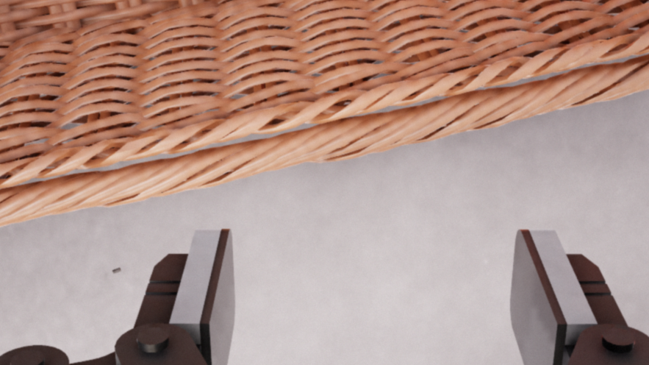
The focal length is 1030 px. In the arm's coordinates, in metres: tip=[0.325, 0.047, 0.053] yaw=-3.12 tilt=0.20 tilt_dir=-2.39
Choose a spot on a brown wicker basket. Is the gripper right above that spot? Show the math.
Brown wicker basket: at (1, 45)
Spot straight below the gripper: (296, 123)
Offset right in the picture ~ -0.085 m
Offset up in the picture ~ 0.029 m
Picture right, in the arm's axes = (cos(yaw), sin(yaw)) = (cos(-3.12), sin(-3.12)) = (-1.000, -0.022)
Picture up, in the arm's axes = (-sin(yaw), cos(yaw)) = (0.022, -1.000)
Move = offset right * picture right + offset up * picture up = -0.085 * (-1.000, -0.022) + 0.029 * (0.022, -1.000) = (0.086, -0.027) m
Goal = tip + move = (0.325, 0.047) + (0.086, -0.027) = (0.411, 0.020) m
Length of the move = sqrt(0.086**2 + (-0.027)**2) = 0.090 m
Lined up (within 0.02 m)? 0.090 >= 0.02, so no
